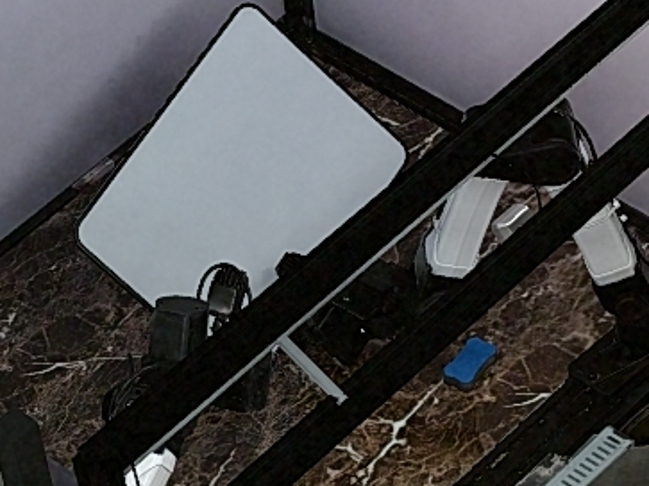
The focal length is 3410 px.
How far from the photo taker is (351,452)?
13.447 feet

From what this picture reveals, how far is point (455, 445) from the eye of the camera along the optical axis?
13.422 feet

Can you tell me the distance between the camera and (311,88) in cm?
430.8

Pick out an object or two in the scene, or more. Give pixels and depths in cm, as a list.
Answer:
- blue eraser (480, 358): 416.1 cm

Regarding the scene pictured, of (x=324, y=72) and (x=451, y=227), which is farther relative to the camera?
(x=324, y=72)

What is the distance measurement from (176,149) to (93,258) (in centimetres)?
18.8

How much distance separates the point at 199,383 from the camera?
2951mm

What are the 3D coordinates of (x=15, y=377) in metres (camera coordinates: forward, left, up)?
(4.232, 0.382, -0.167)

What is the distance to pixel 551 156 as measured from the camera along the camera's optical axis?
3849 mm

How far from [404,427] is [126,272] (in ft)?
1.262

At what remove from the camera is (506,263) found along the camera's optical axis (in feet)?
10.752

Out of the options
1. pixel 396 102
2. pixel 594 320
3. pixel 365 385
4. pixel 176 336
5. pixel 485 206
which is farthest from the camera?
pixel 396 102

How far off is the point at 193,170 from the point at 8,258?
32.2 centimetres

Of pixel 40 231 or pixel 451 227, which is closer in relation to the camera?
pixel 451 227

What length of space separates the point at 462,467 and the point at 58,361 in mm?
539

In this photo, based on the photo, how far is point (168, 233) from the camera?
13.640 feet

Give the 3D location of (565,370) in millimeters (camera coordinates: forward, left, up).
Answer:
(4156, -294, -156)

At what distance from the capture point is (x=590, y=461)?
4050 millimetres
